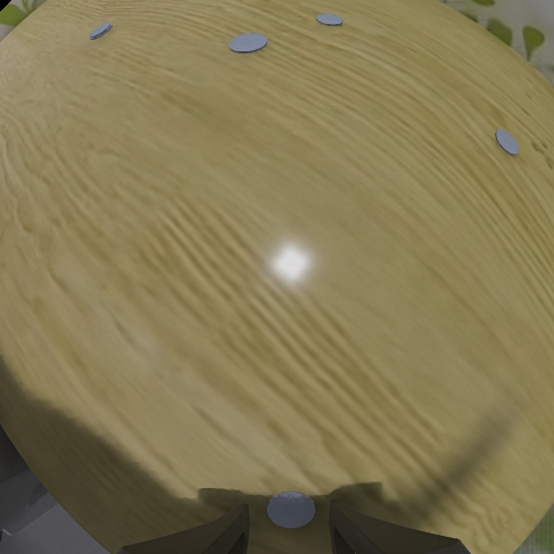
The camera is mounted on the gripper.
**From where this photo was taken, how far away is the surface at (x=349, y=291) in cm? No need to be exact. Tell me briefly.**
12 cm from the camera.

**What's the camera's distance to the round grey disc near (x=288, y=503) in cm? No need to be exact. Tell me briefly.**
About 10 cm from the camera.

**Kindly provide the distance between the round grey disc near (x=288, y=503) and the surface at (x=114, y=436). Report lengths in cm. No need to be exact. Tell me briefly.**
Around 9 cm.

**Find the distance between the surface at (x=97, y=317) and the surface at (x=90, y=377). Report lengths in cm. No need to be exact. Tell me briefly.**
approx 3 cm

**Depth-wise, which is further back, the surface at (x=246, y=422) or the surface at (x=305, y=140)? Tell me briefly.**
Farther: the surface at (x=305, y=140)

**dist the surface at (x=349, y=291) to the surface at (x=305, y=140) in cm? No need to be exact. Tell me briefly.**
Roughly 8 cm.

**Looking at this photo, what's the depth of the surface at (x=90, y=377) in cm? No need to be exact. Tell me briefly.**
12 cm, roughly.

